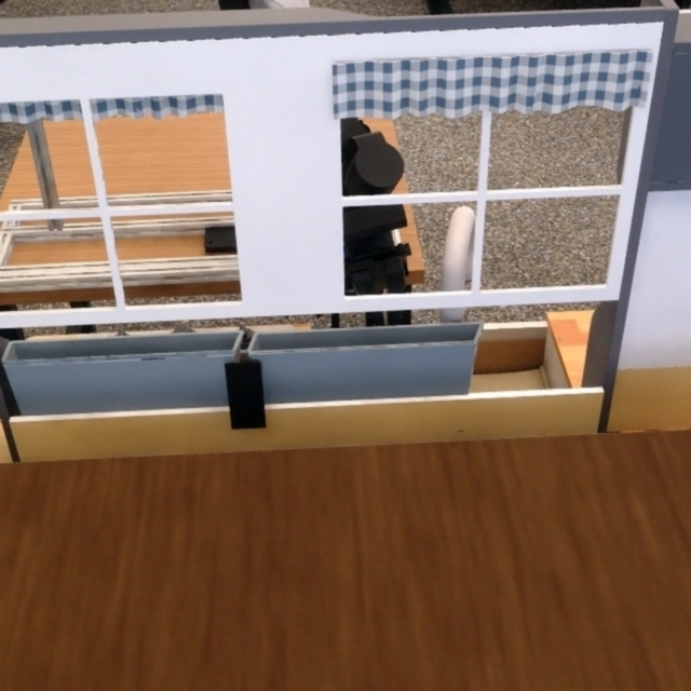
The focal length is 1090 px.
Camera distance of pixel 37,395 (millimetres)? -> ~1164 millimetres
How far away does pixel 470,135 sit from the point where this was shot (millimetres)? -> ~3063 millimetres
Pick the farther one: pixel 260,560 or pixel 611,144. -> Pixel 611,144
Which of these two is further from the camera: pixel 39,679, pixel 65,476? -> Pixel 65,476
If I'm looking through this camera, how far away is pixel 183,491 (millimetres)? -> ~1014 millimetres
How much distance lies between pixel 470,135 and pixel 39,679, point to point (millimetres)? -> ~2443 millimetres
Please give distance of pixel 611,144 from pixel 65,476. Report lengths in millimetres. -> ~2315 millimetres
